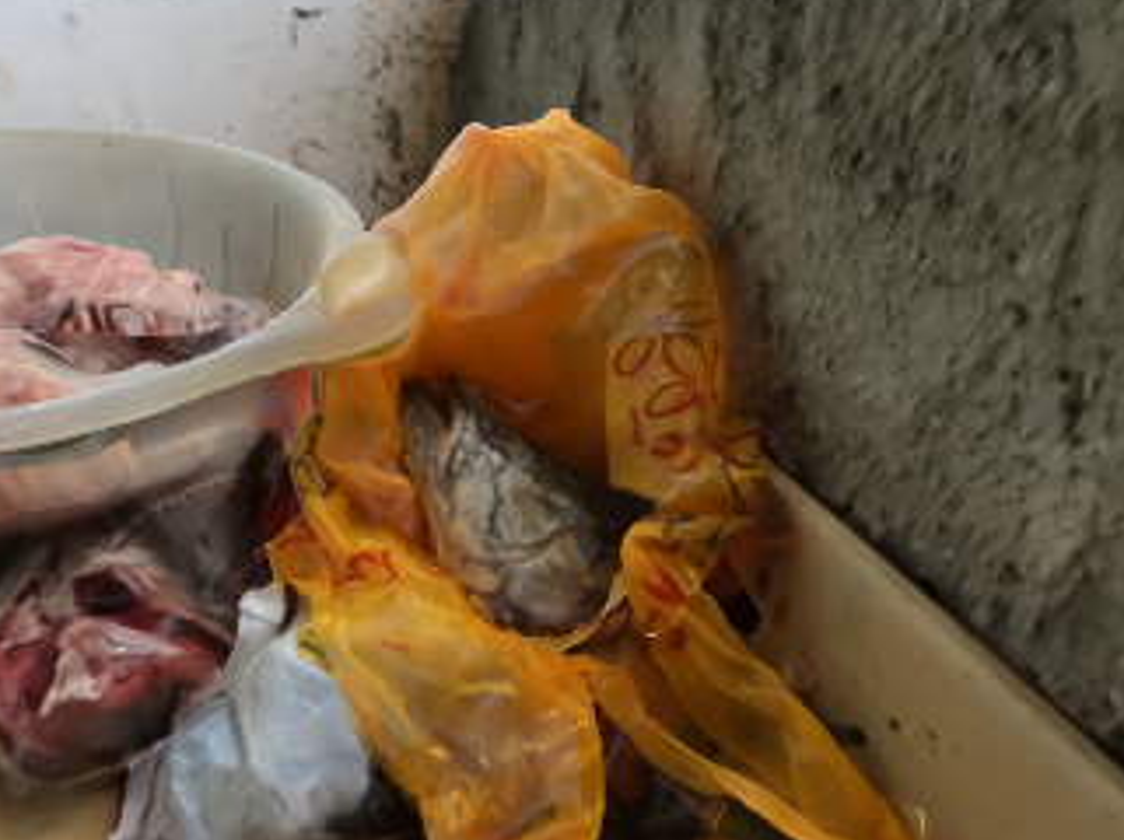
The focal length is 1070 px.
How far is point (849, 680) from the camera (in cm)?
31.5
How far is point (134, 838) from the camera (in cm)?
29.1
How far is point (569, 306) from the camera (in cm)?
35.1
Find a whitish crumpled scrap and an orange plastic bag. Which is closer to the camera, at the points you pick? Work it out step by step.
Whitish crumpled scrap: at (285, 785), depth ≈ 27.9 cm
Orange plastic bag: at (611, 400), depth ≈ 34.0 cm
Compare the depths: 27.9 < 34.0
Answer: whitish crumpled scrap
